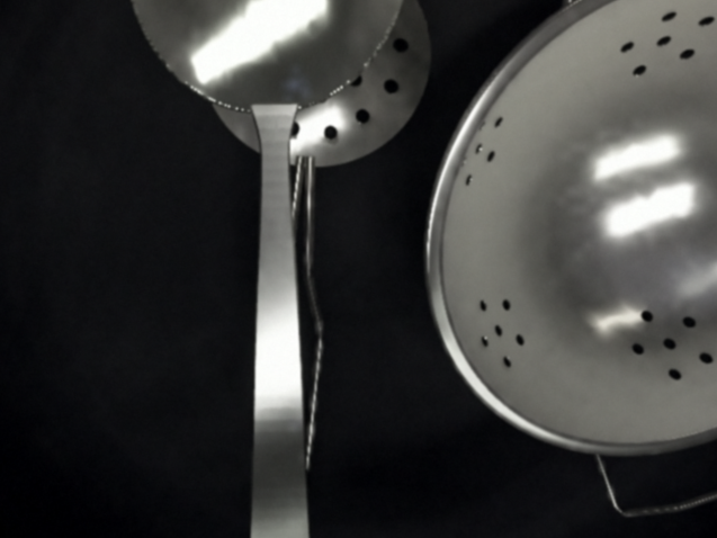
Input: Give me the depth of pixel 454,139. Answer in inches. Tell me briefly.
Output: Around 4.6 in.
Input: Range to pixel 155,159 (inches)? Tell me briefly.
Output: 5.9 in or so.
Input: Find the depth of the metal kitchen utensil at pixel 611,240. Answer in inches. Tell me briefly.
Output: Maybe 6.7 in.
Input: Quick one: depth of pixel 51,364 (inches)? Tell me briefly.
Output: Estimated at 6.4 in.
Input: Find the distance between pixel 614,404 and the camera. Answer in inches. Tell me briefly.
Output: Somewhere near 6.0 in.
